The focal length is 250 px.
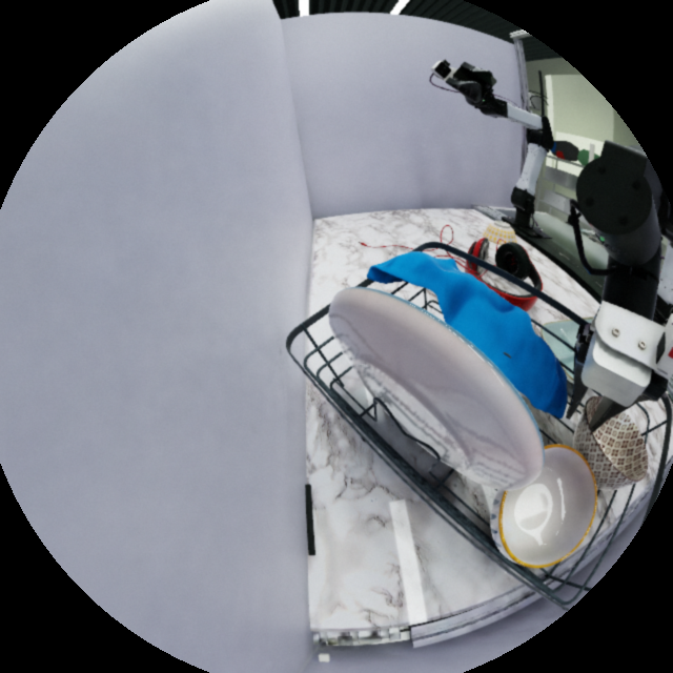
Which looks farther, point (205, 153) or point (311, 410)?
point (311, 410)

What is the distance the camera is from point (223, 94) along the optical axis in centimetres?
12.9

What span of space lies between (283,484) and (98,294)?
185 millimetres

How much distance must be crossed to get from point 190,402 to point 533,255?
83.8cm

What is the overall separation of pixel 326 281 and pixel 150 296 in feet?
1.542

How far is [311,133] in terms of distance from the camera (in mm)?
718

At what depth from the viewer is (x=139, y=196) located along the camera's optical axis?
2.63 inches

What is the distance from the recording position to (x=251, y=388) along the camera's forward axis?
163 millimetres

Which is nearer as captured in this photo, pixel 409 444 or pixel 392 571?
pixel 392 571

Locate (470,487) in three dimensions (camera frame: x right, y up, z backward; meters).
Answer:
(0.142, -0.160, -0.202)

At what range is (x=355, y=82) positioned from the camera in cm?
57.5

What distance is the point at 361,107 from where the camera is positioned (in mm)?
653

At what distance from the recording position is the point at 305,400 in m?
0.317

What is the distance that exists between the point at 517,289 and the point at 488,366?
49.8 centimetres

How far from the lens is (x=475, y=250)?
433mm

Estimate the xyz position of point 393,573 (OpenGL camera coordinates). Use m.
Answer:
(0.054, -0.223, -0.152)

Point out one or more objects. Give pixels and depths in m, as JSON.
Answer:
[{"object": "white plate", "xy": [440, 383], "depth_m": 0.102}, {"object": "blue cloth", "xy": [460, 303], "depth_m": 0.233}, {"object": "dark wire dish rack", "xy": [455, 517], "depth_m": 0.137}]

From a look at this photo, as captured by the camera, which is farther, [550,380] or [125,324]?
[550,380]
